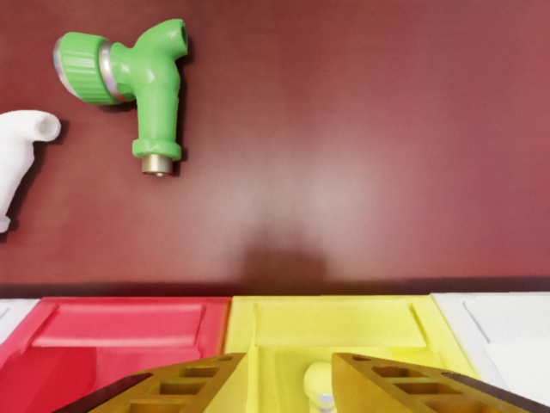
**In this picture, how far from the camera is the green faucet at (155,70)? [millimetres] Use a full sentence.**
Along the camera's viewing axis, the green faucet at (155,70) is 151 millimetres out.

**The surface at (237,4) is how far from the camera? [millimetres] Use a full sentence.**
Measured from the camera, the surface at (237,4) is 181 millimetres away.

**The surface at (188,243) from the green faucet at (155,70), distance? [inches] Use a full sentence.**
Measured in 3D, the distance from the surface at (188,243) to the green faucet at (155,70) is 4.7 inches.

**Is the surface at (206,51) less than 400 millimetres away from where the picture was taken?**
Yes.

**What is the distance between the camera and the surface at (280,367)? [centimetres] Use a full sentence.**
The z-distance from the camera to the surface at (280,367) is 16.9 centimetres.

